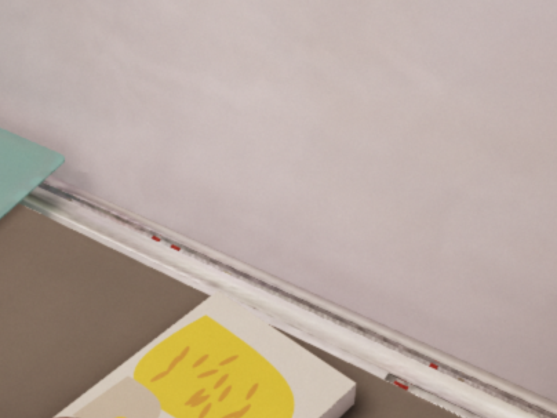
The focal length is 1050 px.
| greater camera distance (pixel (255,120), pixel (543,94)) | Pixel (255,120) |
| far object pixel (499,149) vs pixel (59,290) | Pixel (59,290) |
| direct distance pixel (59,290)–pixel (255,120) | 7.8 inches |
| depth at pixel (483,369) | 31.3 inches |
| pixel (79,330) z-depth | 30.0 inches |
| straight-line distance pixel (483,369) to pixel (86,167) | 15.3 inches |
